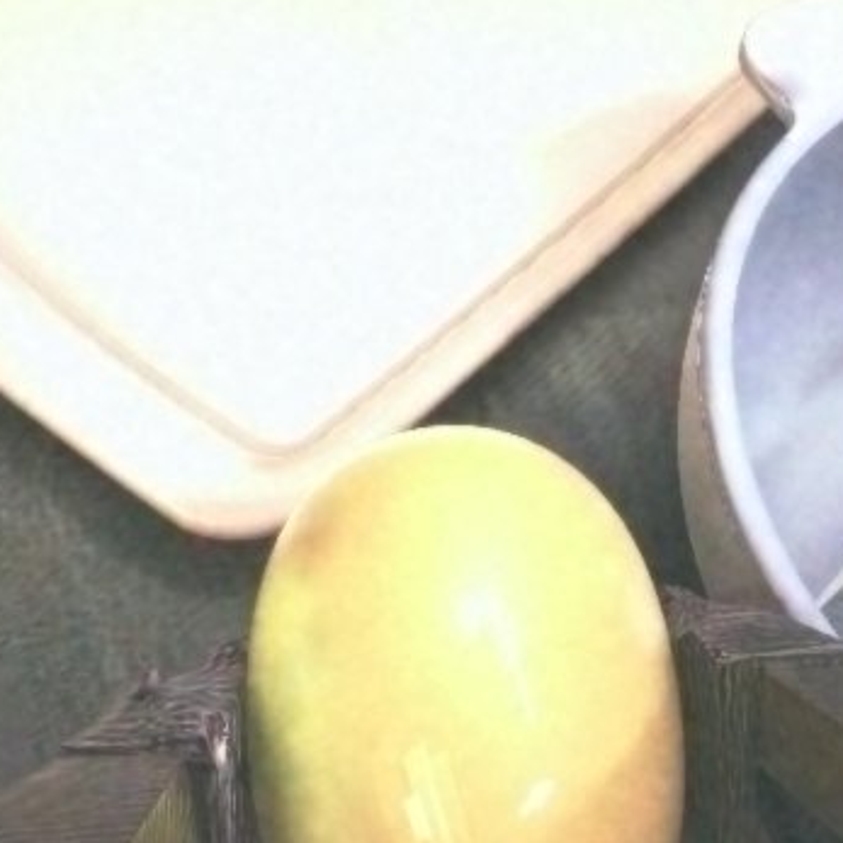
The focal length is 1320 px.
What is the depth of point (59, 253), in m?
0.222
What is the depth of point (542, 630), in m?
0.115
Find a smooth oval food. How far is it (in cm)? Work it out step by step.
Position in the image: (518, 674)
Edge pixels: (245, 714), (682, 714)
Size in pixels = 682 - 245 = 437 px
Actual size ≈ 4.0 cm
Depth = focal length × actual size / size in pixels = 1320 × 4.0 / 437 = 12.1 cm
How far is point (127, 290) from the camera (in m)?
0.219
